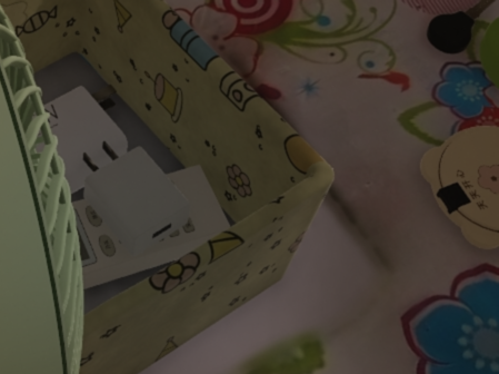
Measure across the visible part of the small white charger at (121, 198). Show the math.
Actual size ≈ 4.1 cm
Edges: (100, 217), (159, 168)
Size in pixels = sqrt((159 - 100)^2 + (217 - 168)^2) = 77 px
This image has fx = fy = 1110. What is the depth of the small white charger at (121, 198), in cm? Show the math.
Depth = focal length * actual size / size in pixels = 1110 * 4.1 / 77 = 59.1 cm
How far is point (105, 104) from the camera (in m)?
0.655
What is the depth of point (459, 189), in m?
0.642
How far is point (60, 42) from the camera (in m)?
0.668
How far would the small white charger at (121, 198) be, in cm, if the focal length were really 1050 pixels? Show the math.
Depth = focal length * actual size / size in pixels = 1050 * 4.1 / 77 = 55.9 cm
